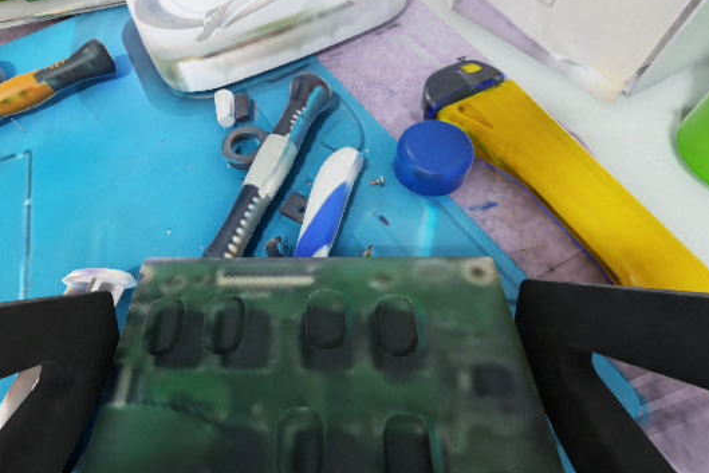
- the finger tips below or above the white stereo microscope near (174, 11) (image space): below
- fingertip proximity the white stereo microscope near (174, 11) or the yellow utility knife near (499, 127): the yellow utility knife
